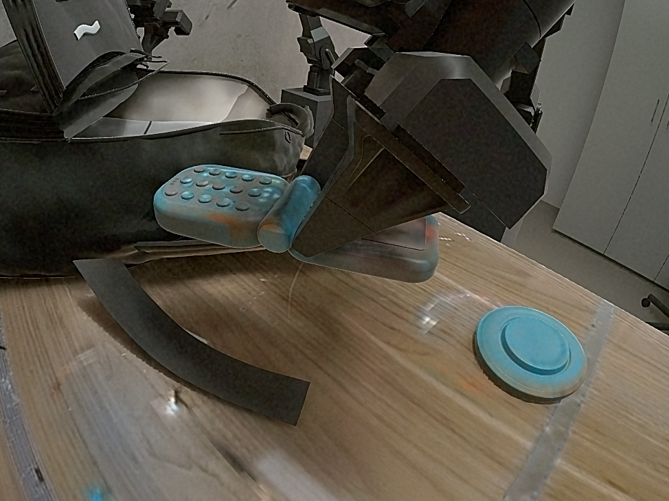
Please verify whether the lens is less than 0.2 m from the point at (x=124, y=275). No
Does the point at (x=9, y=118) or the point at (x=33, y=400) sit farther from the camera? The point at (x=9, y=118)
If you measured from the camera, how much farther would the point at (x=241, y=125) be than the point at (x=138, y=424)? About 0.12 m
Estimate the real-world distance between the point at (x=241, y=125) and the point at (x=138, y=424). About 0.24 m
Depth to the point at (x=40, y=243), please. About 0.24 m
